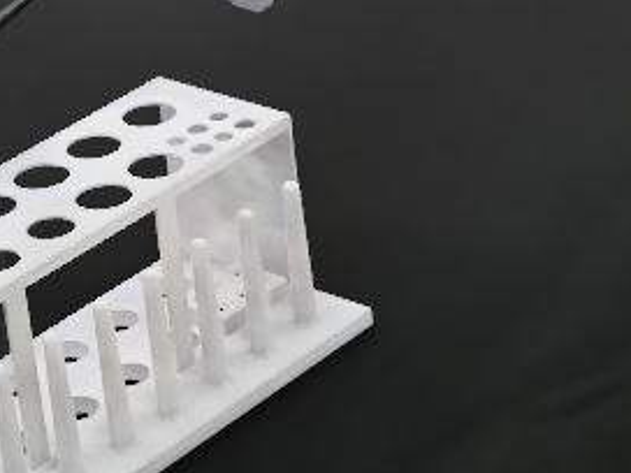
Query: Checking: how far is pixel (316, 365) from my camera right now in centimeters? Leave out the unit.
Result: 120
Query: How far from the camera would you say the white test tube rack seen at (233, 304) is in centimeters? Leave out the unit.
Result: 121
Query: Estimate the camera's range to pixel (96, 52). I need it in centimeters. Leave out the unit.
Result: 148
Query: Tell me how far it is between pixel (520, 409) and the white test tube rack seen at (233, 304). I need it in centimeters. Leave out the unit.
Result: 13
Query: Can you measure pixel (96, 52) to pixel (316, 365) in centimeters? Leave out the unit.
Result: 33
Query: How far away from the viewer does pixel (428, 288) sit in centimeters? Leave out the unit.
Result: 124
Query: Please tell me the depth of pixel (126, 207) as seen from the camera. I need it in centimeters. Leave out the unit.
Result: 114
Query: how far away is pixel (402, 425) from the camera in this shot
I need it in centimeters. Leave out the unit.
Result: 115
